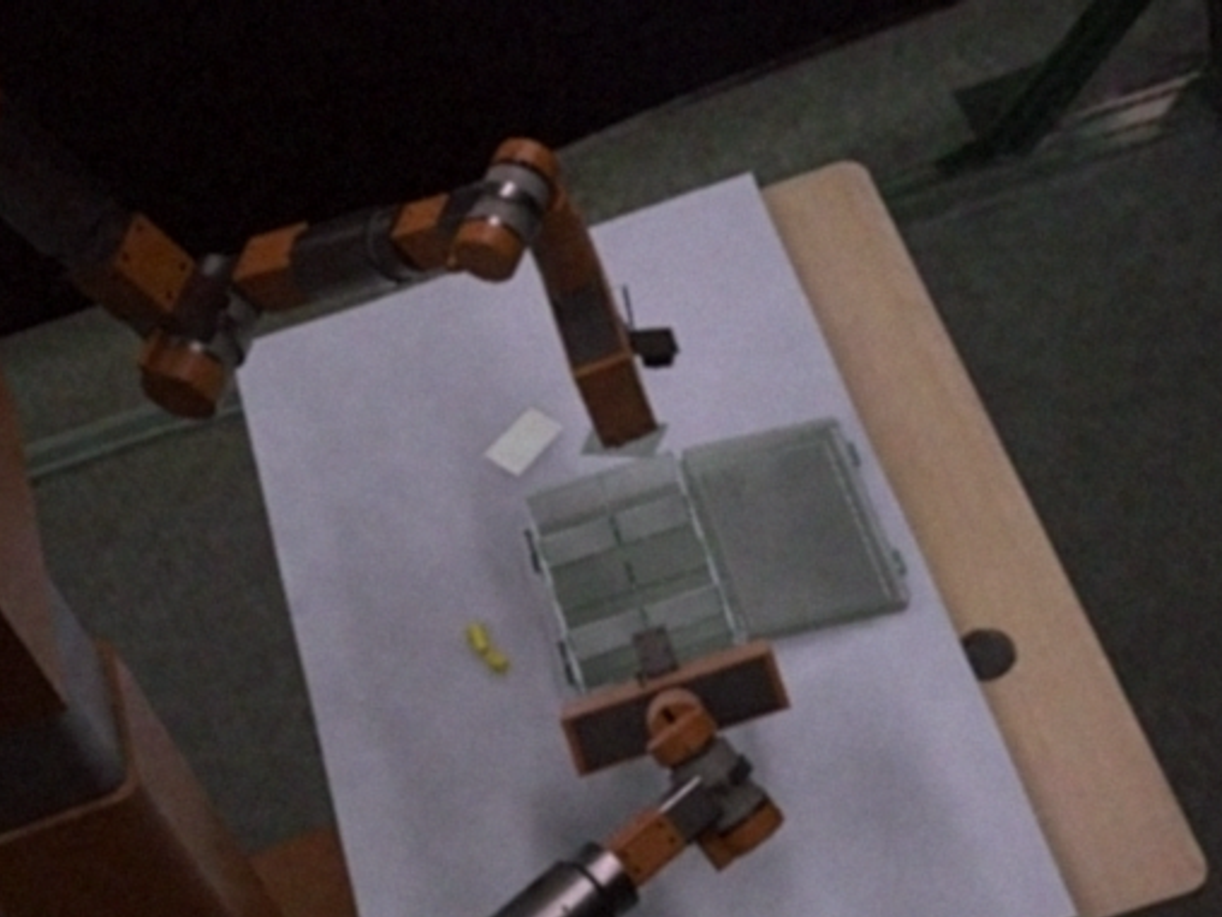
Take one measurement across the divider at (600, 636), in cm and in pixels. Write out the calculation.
True size ≈ 5.8 cm
Opposite edges: (572, 646), (642, 623)
Size in pixels = sqrt((642 - 572)^2 + (646 - 623)^2) = 74 px
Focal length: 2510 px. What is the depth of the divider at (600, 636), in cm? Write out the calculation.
Distance from the camera = focal length * true size / size in pixels = 2510 * 5.8 / 74 = 196.7 cm
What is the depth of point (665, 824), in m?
1.603
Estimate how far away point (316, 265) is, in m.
1.808
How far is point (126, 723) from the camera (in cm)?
173.3
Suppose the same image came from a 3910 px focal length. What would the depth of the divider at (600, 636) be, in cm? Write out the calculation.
Distance from the camera = focal length * true size / size in pixels = 3910 * 5.8 / 74 = 306.5 cm
